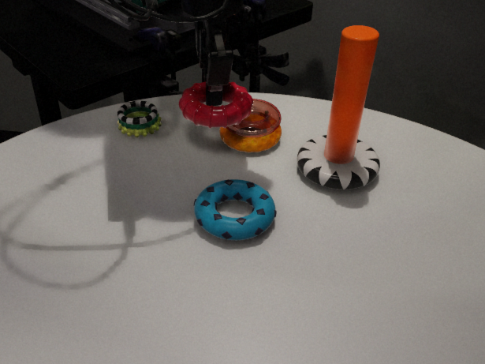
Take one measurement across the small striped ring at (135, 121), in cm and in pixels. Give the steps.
Real span ≈ 6.0 cm
Edges: (117, 112), (157, 112)
Span in the image = 157 − 117 = 40 px
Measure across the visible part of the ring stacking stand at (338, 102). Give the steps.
Real span ≈ 16.5 cm
Edges: (338, 53), (338, 189)
Span in the image = 189 − 53 = 136 px
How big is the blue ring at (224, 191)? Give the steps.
Real span ≈ 9.4 cm
Edges: (194, 209), (275, 209)
Span in the image = 275 − 194 = 81 px
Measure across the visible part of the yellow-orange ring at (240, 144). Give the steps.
Real span ≈ 8.1 cm
Edges: (222, 140), (280, 138)
Span in the image = √((280 − 222)² + (140 − 138)²) = 58 px
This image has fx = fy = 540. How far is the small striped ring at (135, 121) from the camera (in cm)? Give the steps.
Distance = focal length × real span ÷ span in the image = 540 × 6.0 ÷ 40 = 81.0 cm
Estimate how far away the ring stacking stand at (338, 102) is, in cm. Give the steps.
Distance = focal length × real span ÷ span in the image = 540 × 16.5 ÷ 136 = 65.5 cm
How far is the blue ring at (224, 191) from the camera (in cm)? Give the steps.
Distance = focal length × real span ÷ span in the image = 540 × 9.4 ÷ 81 = 62.7 cm
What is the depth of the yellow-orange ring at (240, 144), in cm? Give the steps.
Distance = focal length × real span ÷ span in the image = 540 × 8.1 ÷ 58 = 75.4 cm
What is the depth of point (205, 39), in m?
0.677
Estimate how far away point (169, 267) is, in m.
0.600
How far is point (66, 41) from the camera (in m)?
1.078
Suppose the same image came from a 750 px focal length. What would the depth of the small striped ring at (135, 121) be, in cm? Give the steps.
Distance = focal length × real span ÷ span in the image = 750 × 6.0 ÷ 40 = 112.5 cm
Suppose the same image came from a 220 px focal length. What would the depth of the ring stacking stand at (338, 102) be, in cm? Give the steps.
Distance = focal length × real span ÷ span in the image = 220 × 16.5 ÷ 136 = 26.7 cm
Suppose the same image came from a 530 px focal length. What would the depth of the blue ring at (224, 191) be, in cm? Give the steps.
Distance = focal length × real span ÷ span in the image = 530 × 9.4 ÷ 81 = 61.5 cm
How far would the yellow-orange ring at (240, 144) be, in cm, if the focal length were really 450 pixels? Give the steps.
Distance = focal length × real span ÷ span in the image = 450 × 8.1 ÷ 58 = 62.8 cm
